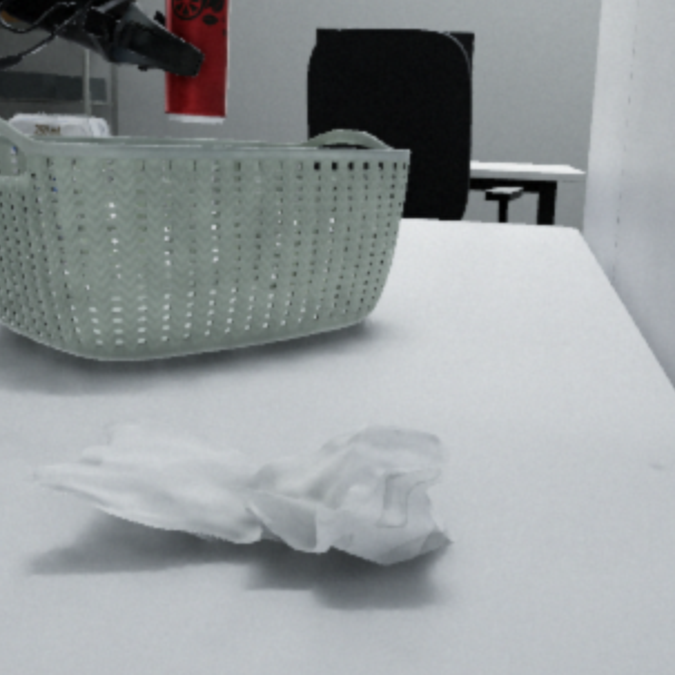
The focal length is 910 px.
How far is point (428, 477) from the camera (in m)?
0.217
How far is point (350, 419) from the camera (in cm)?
34.0
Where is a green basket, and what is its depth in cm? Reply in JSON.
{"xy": [346, 279], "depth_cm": 45.9}
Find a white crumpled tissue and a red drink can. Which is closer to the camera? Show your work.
White crumpled tissue: pixel (181, 486), depth ≈ 23.3 cm
Red drink can: pixel (208, 14), depth ≈ 80.2 cm
Depths: 23.3 < 80.2
Closer: white crumpled tissue
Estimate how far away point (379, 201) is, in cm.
46.3
